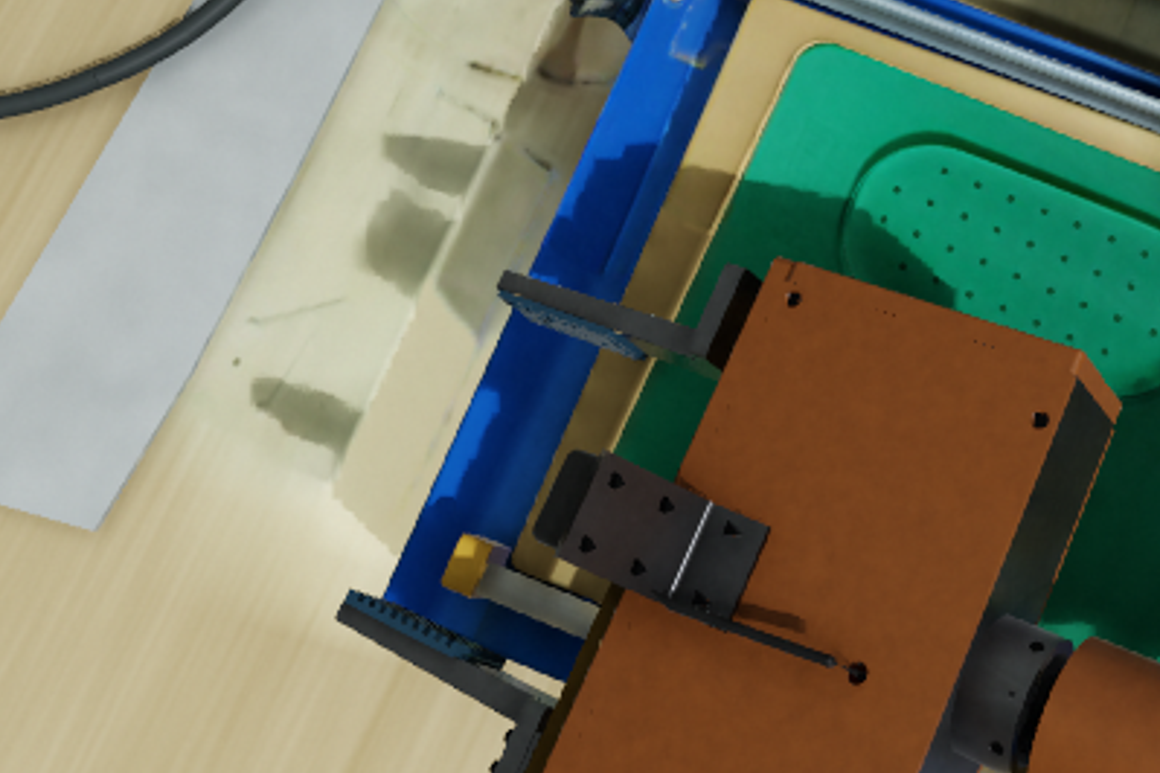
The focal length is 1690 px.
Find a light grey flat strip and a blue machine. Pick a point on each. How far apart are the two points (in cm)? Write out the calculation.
Light grey flat strip: pixel (263, 77), depth ≈ 67.2 cm
Blue machine: pixel (693, 149), depth ≈ 54.4 cm
Offset across the image ≈ 18.2 cm
Depth offset = 67.2 - 54.4 = 12.8 cm
Distance = sqrt(offset across the image^2 + depth offset^2) = sqrt(18.2^2 + 12.8^2) = 22.3 cm
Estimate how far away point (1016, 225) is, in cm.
53.1
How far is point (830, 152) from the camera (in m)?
0.539
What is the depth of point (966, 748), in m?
0.383
